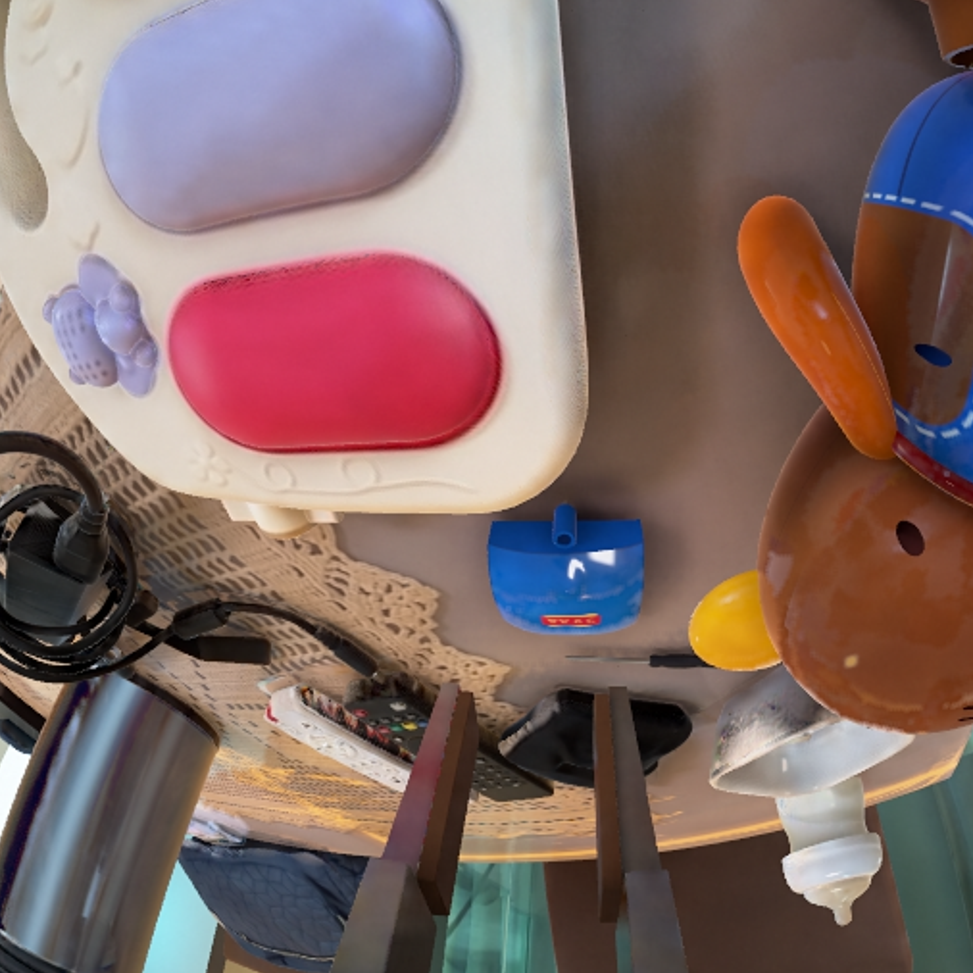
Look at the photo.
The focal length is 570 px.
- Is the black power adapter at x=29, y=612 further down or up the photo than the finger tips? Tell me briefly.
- The black power adapter at x=29, y=612 is further up in the photo.
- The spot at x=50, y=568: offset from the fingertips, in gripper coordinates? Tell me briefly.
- Go 20.8cm left, 1.1cm down and 4.9cm forward.
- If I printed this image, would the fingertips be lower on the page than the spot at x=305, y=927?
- No.
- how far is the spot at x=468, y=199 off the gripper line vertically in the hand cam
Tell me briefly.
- Should be 10.3cm up.
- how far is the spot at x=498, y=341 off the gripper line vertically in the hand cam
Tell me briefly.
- Should be 7.5cm up.
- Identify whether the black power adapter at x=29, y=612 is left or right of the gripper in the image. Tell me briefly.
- Should be left.
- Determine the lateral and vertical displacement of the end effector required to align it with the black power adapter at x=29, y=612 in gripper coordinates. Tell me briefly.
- You'd move 26.1cm left and 4.9cm down.
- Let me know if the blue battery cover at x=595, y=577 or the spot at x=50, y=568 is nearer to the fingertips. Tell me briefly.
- It's the blue battery cover.
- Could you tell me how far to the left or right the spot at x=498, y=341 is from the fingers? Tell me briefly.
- Probably 0.7cm left.
